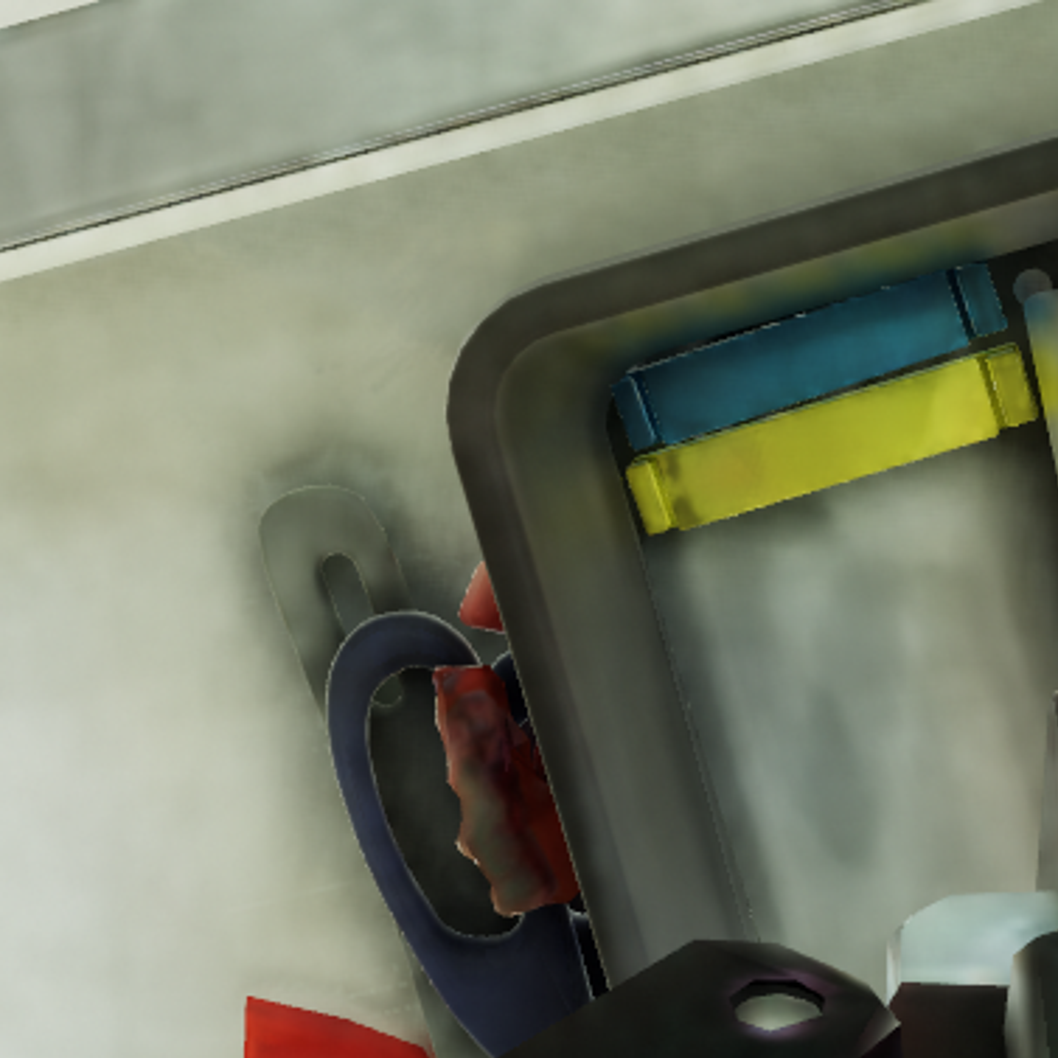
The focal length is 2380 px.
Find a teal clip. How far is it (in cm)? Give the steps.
Location: (663, 394)
Edge pixels: (620, 418), (995, 292)
Span in the image = √((995 − 620)² + (418 − 292)²) = 396 px
Physical span ≈ 6.2 cm
Distance from the camera = focal length × physical span ÷ span in the image = 2380 × 6.2 ÷ 396 = 37.3 cm
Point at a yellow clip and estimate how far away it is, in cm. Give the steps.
Location: (921, 413)
Edge pixels: (634, 501), (1029, 381)
Span in the image = √((1029 − 634)² + (501 − 381)²) = 413 px
Physical span ≈ 6.5 cm
Distance from the camera = focal length × physical span ÷ span in the image = 2380 × 6.5 ÷ 413 = 37.5 cm
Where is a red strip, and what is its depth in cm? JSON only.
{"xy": [307, 1039], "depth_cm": 42.2}
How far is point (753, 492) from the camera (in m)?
0.377
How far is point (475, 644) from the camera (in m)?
0.406
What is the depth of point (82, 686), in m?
0.412
